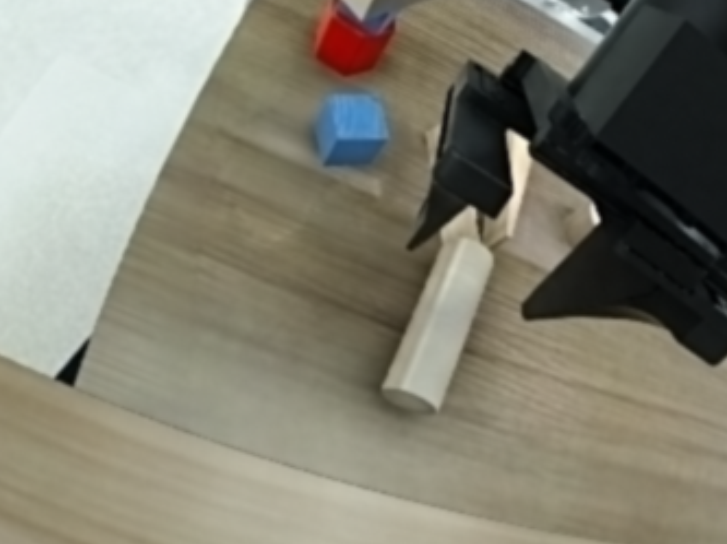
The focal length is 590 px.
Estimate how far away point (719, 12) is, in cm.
13.7
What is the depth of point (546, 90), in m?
0.167
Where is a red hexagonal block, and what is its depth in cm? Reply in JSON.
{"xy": [335, 31], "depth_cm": 31.5}
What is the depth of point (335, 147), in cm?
29.9
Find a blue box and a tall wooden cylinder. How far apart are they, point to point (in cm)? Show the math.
Blue box: at (341, 116), depth ~ 29.7 cm
Tall wooden cylinder: at (459, 265), depth ~ 29.6 cm
Gap in the image plane ~ 9.8 cm
Depth gap = 29.7 - 29.6 = 0.1 cm
Straight-line distance = sqrt(gap in the image plane**2 + depth gap**2) = sqrt(9.8**2 + 0.1**2) = 9.8 cm
